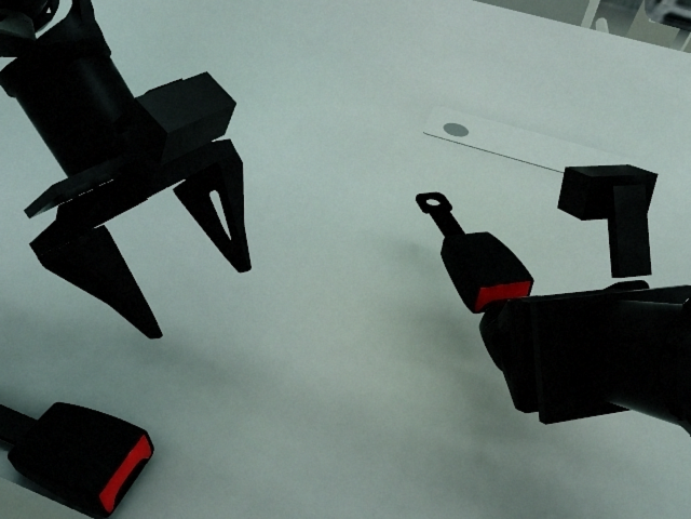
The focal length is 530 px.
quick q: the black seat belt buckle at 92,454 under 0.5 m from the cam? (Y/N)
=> Y
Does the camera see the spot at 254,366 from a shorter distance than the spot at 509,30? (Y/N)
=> Y
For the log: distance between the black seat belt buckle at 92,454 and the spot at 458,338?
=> 0.298 m
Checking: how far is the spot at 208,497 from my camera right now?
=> 0.344 m
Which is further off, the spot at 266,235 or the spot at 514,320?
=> the spot at 266,235
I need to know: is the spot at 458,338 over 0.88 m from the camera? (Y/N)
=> N
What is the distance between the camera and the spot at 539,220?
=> 0.615 m
